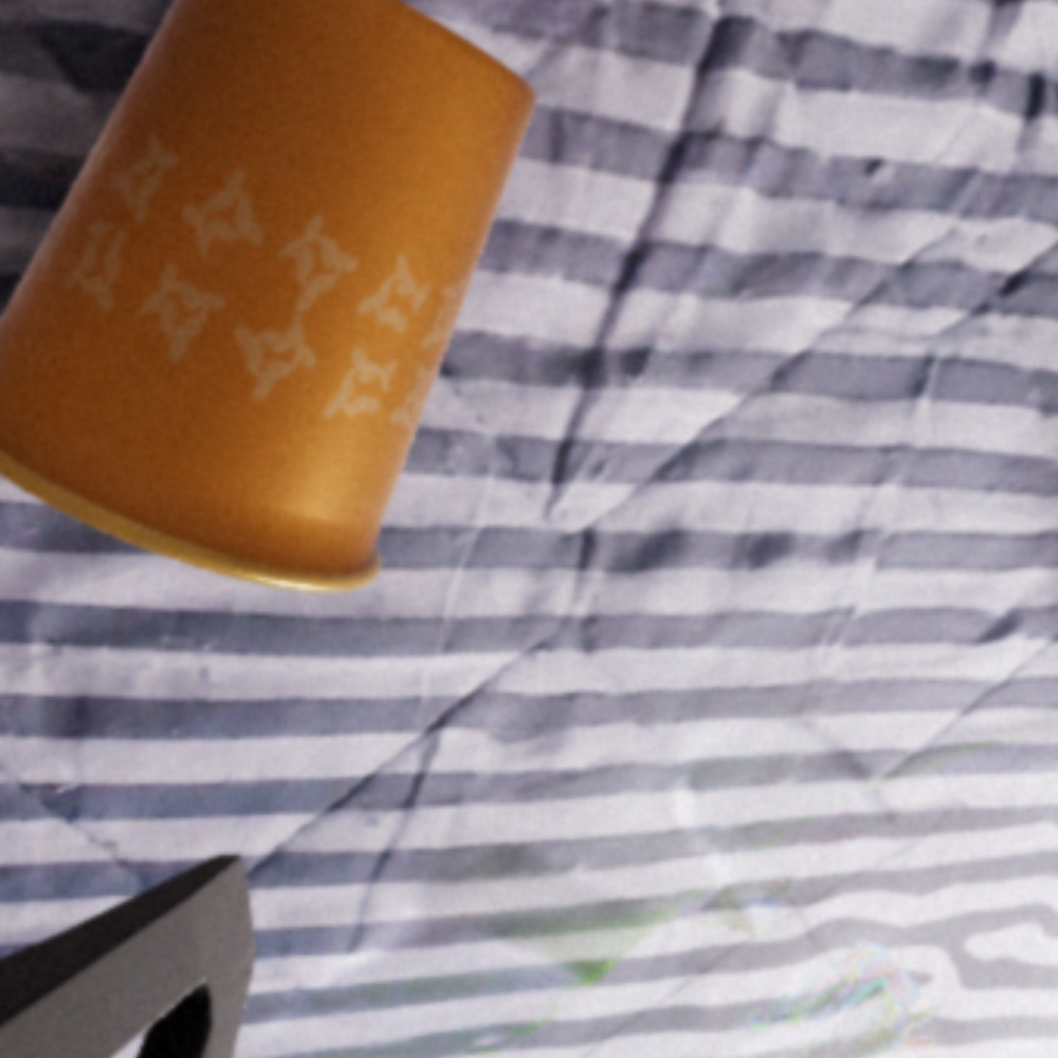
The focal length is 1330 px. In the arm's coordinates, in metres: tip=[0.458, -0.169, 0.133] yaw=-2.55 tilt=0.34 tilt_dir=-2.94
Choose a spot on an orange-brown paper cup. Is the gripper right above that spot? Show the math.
Orange-brown paper cup: pixel (310, 257)
Going straight down, the gripper lands at: (454, 426)
Error right in the image ≈ -0.029 m
Error up in the image ≈ 0.054 m
Image right, in the arm's axes = (cos(yaw), sin(yaw)) = (cos(-2.55), sin(-2.55)) = (-0.830, -0.558)
Image up, in the arm's axes = (-sin(yaw), cos(yaw)) = (0.558, -0.830)
Move = error right × image right + error up × image up = -0.029 × (-0.830, -0.558) + 0.054 × (0.558, -0.830) = (0.054, -0.029) m
Goal = tip + move = (0.458, -0.169) + (0.054, -0.029) = (0.512, -0.198) m
Distance to move = √(0.054² + (-0.029)²) = 0.061 m
Lined up (within 0.02 m)? 0.061 ≥ 0.02, so no
